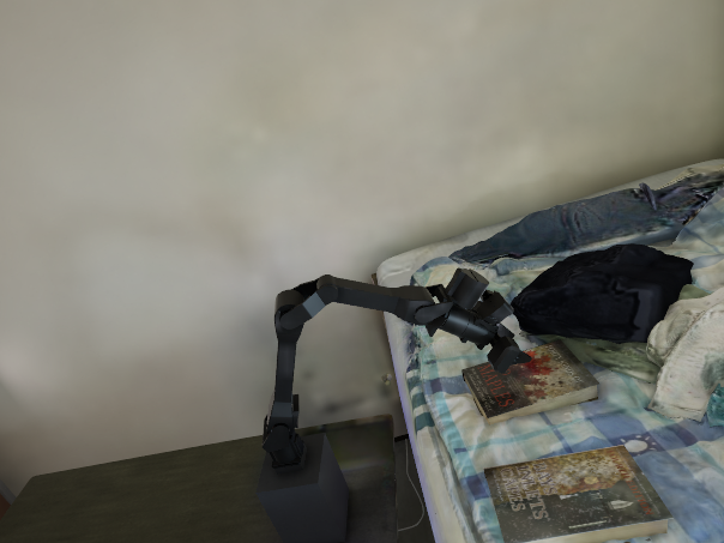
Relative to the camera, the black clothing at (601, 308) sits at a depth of 1.1 m.
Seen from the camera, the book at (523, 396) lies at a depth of 1.1 m.
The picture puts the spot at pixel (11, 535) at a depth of 1.4 m.
